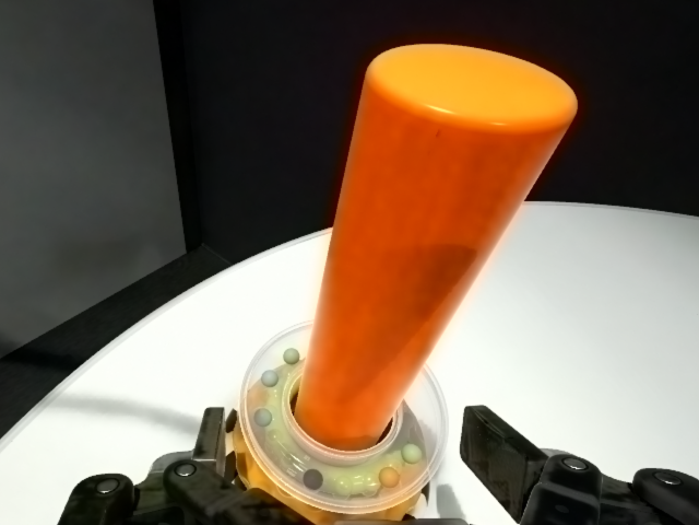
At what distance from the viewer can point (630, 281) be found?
15.40 inches

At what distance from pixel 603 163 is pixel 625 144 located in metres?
0.04

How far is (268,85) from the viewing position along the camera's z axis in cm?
136.3

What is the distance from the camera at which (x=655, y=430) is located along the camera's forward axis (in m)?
0.28

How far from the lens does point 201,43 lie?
144.1 cm

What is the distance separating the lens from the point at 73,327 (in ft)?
4.83

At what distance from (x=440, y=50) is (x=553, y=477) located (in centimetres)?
10.3

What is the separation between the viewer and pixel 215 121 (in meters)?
1.57

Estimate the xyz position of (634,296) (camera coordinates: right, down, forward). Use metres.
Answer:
(0.199, 0.034, 0.377)

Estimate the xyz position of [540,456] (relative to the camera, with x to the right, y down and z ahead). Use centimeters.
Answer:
(5.0, 5.7, 12.9)

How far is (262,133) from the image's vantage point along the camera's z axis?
146.1 cm

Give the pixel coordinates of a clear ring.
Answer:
(388, 481)

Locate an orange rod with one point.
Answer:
(428, 121)

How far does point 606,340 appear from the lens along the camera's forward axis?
0.33 m
